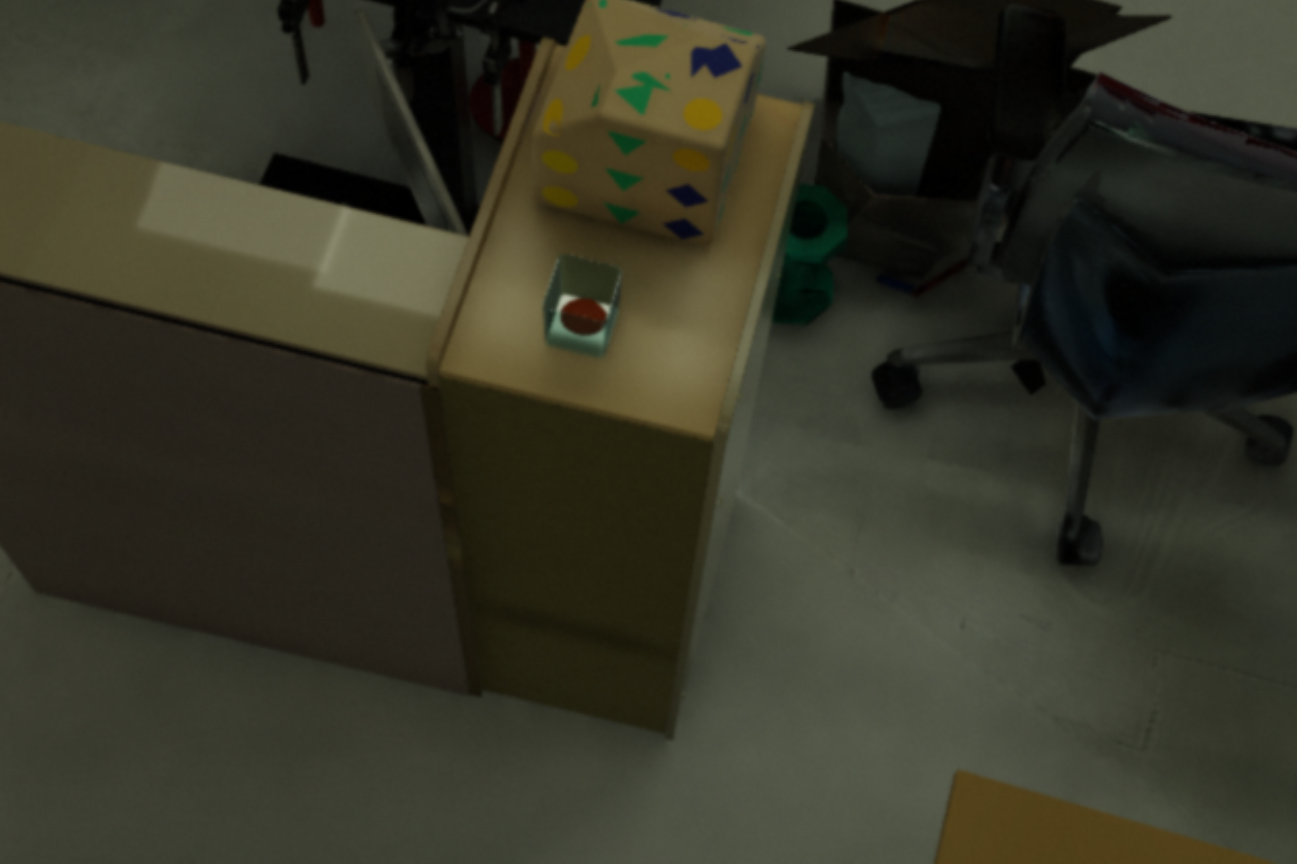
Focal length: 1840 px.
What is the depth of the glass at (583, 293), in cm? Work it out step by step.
True size ≈ 9.2 cm
Edges: (569, 352), (592, 259)
Size in pixels = √((592 - 569)² + (352 - 259)²) = 96 px
Distance from the camera = focal length × true size / size in pixels = 1840 × 9.2 / 96 = 176.3 cm
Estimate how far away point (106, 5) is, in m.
3.008
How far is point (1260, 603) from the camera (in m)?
2.772
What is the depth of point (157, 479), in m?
2.045
